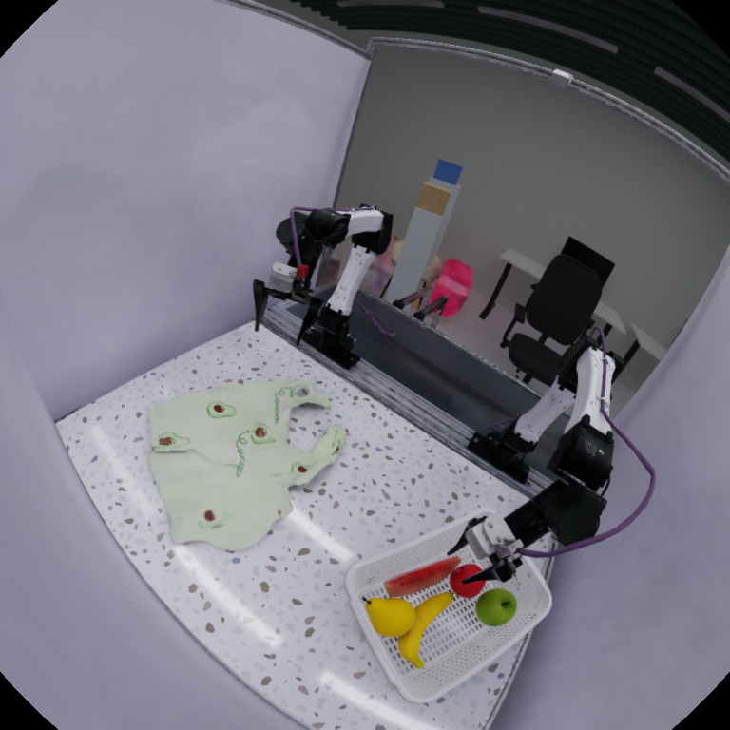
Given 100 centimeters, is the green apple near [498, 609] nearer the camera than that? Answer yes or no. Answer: Yes.
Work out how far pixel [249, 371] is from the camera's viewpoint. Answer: ~86.0 centimeters.
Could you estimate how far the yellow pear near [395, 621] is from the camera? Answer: ~40.1 centimeters.
